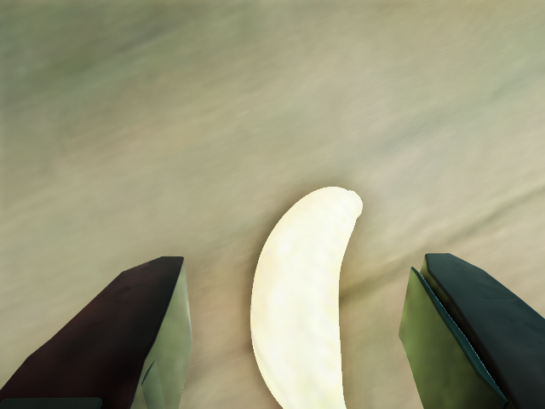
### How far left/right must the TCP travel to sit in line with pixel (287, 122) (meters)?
left 0.001 m

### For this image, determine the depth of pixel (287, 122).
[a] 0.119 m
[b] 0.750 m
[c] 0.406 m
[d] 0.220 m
[a]

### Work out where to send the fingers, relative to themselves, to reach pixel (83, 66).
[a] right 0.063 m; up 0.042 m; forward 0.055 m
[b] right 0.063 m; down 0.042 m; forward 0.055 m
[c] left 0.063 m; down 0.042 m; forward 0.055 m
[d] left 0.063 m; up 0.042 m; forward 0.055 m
[d]

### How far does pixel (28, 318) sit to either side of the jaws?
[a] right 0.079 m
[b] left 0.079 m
[b]

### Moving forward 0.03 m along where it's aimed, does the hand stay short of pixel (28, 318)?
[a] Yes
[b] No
[b]

